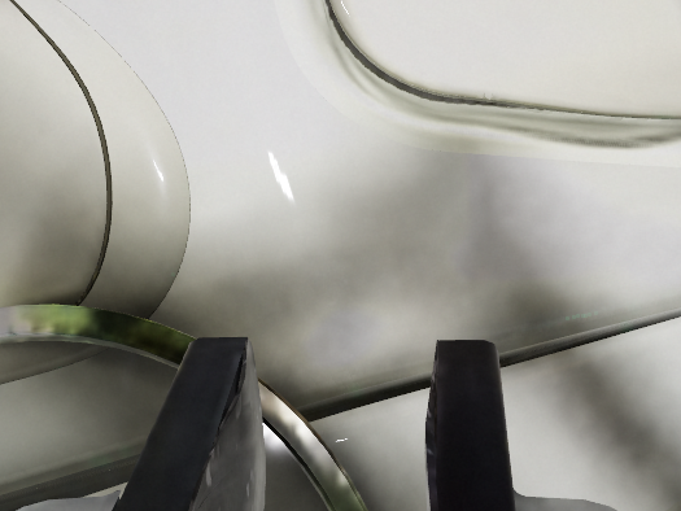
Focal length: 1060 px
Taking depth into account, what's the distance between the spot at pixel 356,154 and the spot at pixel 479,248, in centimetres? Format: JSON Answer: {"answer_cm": 5}
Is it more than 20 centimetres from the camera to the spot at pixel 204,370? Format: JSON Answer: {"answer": false}
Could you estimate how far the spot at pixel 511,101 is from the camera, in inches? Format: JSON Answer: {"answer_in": 13}
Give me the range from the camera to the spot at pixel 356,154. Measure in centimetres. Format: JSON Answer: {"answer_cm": 31}
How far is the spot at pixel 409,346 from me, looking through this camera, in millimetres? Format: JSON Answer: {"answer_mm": 299}
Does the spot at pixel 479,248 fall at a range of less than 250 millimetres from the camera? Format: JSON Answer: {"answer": false}
